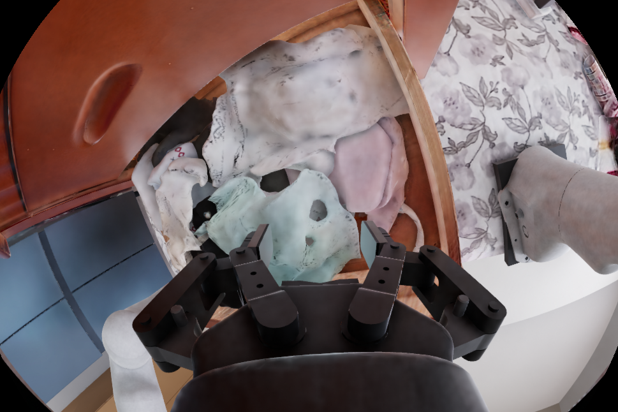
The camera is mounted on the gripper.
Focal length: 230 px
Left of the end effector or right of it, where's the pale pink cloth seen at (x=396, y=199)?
Right
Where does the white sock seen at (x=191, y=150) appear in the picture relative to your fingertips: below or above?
Above
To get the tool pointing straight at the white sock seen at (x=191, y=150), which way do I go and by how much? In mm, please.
146 mm to the left, 58 mm up
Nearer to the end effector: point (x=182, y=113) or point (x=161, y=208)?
Point (x=161, y=208)
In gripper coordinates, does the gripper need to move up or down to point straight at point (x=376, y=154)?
Up
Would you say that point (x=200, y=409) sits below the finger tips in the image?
Yes
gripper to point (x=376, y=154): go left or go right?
Right
